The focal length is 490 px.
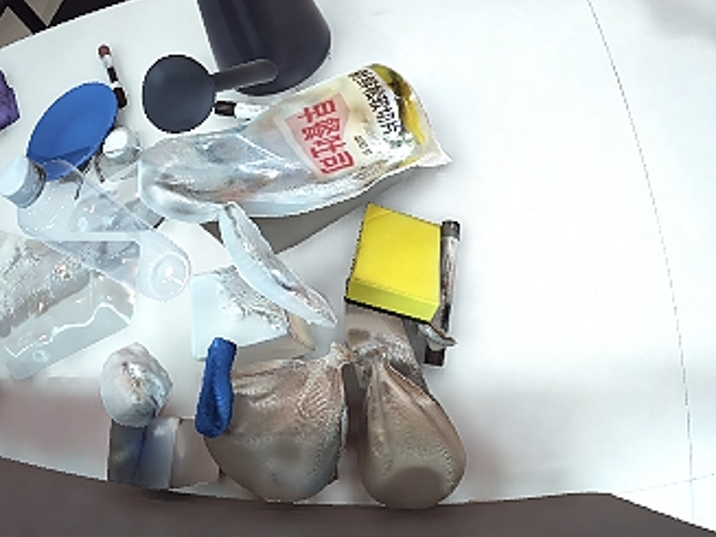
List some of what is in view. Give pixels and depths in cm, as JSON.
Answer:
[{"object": "plastic bag", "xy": [274, 312], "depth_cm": 36.1}, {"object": "brown bag", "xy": [428, 443], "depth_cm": 32.4}, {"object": "watering can", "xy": [261, 47], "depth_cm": 47.6}]

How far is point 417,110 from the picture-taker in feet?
1.386

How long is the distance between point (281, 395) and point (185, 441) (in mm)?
110

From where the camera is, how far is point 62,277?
1.636 feet

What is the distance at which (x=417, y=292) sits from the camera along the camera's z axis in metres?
0.373

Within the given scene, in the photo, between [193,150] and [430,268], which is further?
[430,268]

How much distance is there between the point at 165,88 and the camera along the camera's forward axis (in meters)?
0.284

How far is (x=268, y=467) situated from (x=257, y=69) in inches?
14.04

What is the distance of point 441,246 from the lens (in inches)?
17.34

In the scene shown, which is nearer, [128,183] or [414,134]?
[414,134]

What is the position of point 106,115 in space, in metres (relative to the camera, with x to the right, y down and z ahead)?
(-0.338, -0.201, 0.579)

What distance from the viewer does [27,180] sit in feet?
0.904

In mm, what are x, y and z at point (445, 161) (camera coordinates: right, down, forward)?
(85, -105, 470)

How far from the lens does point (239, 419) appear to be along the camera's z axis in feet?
1.043

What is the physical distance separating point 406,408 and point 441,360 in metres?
0.084

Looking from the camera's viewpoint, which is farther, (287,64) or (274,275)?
(287,64)

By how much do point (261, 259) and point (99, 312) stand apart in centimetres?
27.5

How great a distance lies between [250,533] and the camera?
26.4 centimetres
